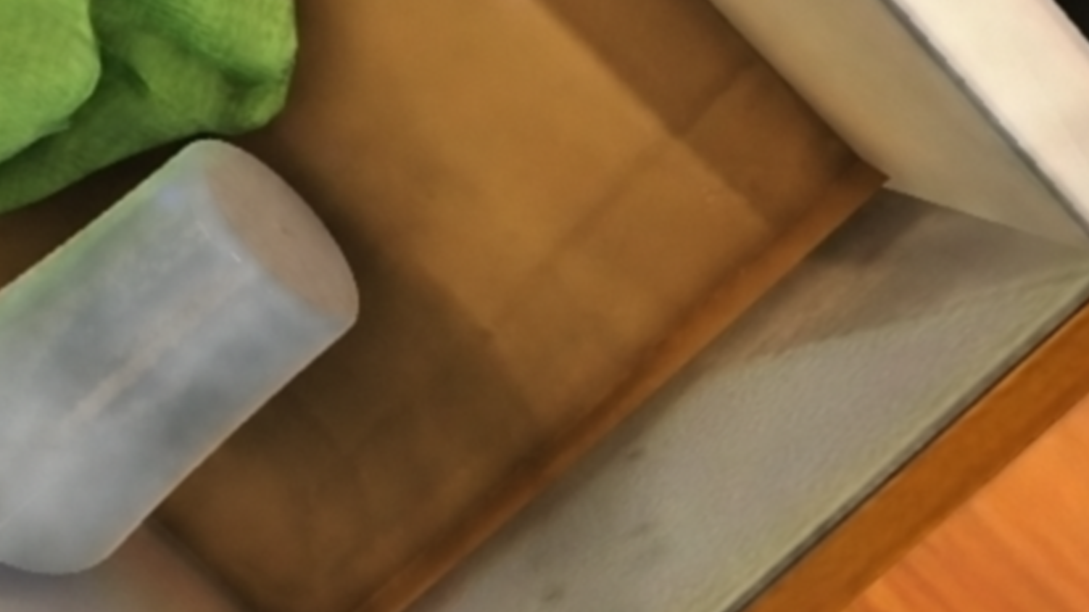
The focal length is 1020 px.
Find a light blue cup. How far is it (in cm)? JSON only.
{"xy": [80, 452], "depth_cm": 15.8}
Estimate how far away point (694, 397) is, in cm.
17.3
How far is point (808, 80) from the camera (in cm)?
15.8
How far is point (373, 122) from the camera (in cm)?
18.0
